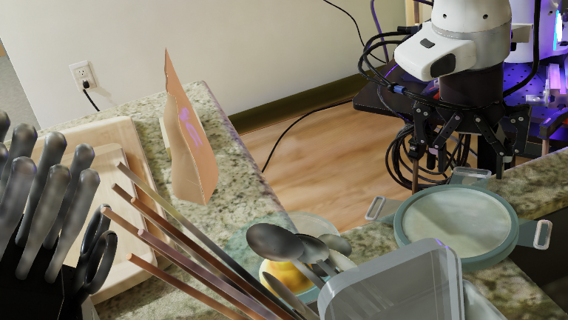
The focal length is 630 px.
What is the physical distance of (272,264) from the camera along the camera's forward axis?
2.433ft

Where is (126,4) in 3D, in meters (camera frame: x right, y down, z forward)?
(-0.572, -0.564, 2.295)

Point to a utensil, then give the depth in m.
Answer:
(276, 284), 0.547 m

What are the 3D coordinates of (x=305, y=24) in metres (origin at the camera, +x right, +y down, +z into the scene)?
(0.089, -0.553, 2.581)

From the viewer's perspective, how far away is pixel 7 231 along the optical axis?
547 mm

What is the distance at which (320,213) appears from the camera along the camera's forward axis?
2.204m

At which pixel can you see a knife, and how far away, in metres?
(9, 198), 0.533 metres

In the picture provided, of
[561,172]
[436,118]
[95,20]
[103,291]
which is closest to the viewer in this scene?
[103,291]

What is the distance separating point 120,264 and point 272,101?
1.951 meters

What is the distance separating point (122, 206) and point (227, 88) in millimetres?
1740

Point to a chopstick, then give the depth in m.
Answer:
[260,298], 0.549 m

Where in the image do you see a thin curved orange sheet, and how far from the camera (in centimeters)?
[196, 155], 89.0 centimeters

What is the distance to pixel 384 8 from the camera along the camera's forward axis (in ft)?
8.765

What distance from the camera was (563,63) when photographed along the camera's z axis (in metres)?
1.213

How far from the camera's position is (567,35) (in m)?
1.240

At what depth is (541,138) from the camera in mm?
1092

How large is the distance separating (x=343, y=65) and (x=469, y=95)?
202.7 centimetres

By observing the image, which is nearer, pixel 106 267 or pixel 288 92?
pixel 106 267

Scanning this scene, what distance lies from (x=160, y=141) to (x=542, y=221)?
0.636 metres

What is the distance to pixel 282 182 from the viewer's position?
239.1cm

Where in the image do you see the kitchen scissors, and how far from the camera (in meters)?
[101,247], 0.616 meters

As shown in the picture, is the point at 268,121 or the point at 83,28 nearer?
the point at 83,28
